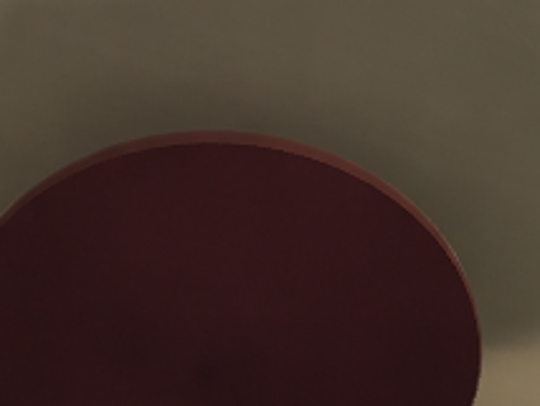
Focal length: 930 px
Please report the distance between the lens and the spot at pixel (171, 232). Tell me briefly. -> About 0.142 m from the camera.
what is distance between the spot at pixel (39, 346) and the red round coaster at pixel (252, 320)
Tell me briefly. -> About 0.036 m.
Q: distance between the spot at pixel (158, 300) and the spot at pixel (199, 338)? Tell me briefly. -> roughly 0.010 m
